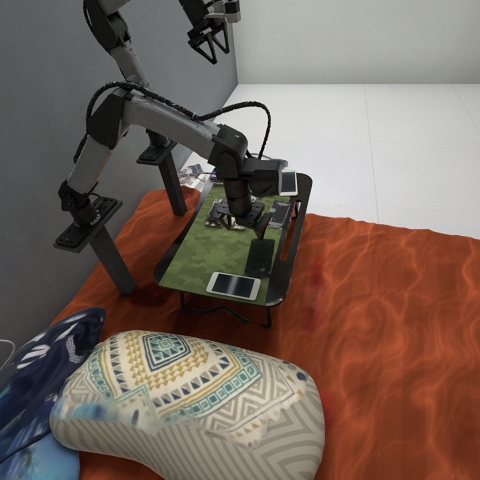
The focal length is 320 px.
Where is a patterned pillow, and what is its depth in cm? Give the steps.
Location: (169, 378)
Edge pixels: (62, 386), (324, 435)
Apparent size = sqrt((324 - 62)^2 + (435 - 386)^2) = 267 px
Physical size: about 63.0 cm
Distance = focal length * physical size / apparent size = 320 * 63.0 / 267 = 75.5 cm
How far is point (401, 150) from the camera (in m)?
1.811
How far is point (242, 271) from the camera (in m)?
0.914
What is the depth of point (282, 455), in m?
0.655
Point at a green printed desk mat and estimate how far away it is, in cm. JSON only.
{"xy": [198, 246], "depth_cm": 100.0}
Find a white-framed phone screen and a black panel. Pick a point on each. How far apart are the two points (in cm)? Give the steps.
White-framed phone screen: at (216, 281), depth: about 89.0 cm
Black panel: at (262, 251), depth: about 95.3 cm
Gap across the image: about 15.5 cm
Depth gap = 95.3 - 89.0 = 6.3 cm
Total distance = sqrt(gap across the image^2 + depth gap^2) = sqrt(15.5^2 + 6.3^2) = 16.7 cm
